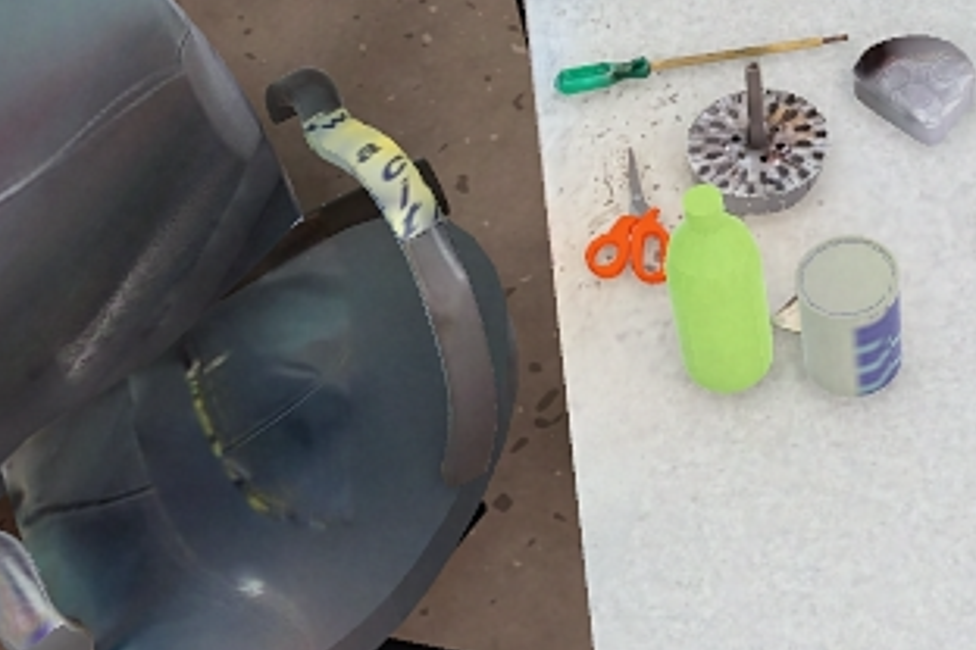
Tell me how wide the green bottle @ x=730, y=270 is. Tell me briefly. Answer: Somewhere near 0.08 metres.
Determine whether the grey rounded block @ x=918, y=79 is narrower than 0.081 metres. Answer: No
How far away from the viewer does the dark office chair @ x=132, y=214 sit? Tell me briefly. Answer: It's about 2.33 metres away.
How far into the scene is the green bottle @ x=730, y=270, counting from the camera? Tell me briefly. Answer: I'd say 1.81 metres.
